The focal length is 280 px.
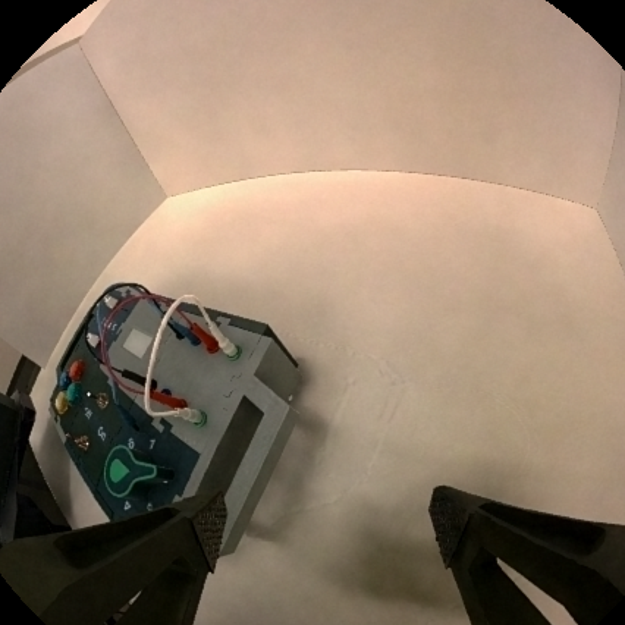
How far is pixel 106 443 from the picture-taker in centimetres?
19.0

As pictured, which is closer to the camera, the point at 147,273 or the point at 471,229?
the point at 471,229

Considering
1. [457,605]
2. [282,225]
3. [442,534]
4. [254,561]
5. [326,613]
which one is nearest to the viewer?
[442,534]

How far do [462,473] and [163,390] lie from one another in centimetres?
25.7

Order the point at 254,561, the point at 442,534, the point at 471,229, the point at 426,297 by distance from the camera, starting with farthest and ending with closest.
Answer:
the point at 471,229 > the point at 426,297 > the point at 254,561 > the point at 442,534

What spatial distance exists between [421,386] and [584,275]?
273mm

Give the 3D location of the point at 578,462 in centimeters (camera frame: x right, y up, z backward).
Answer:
(23.3, -12.6, -13.3)

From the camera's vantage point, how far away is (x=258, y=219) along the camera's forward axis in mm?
463

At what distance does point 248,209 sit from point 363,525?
0.52m

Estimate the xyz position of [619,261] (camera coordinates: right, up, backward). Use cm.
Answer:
(43.7, 8.6, -21.3)

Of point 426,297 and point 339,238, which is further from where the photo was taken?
point 339,238

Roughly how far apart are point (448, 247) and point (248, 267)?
0.894 feet

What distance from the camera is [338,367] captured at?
0.26 metres

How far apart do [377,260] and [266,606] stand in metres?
0.39

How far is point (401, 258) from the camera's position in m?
0.32

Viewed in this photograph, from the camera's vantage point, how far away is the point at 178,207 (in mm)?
646

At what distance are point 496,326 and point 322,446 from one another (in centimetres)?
20.6

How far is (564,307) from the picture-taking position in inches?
8.56

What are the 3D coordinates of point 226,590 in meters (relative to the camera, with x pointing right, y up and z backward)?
(-0.084, -0.256, -0.154)

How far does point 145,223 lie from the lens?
26.59 inches

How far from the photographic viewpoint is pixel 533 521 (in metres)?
0.04

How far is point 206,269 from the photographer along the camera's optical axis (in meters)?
0.42

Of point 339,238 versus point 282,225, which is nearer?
point 339,238
